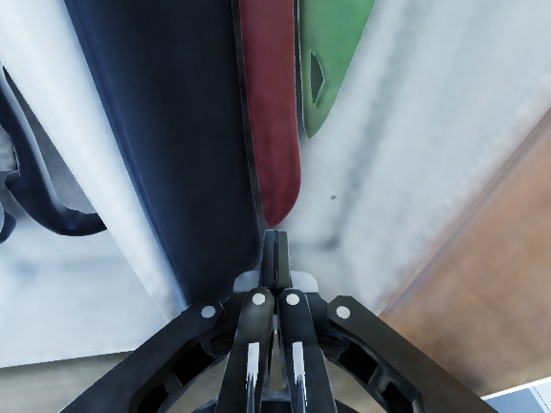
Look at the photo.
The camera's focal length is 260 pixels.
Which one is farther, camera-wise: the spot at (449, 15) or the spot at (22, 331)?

The spot at (22, 331) is the more distant one.

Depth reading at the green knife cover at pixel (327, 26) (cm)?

7.5 centimetres, roughly.

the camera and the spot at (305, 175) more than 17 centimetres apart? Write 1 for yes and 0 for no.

0

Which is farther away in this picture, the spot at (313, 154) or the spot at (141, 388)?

The spot at (313, 154) is the more distant one.

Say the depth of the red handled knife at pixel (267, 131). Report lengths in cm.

Around 9.1 centimetres.

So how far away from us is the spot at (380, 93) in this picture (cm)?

Around 9.7 centimetres.

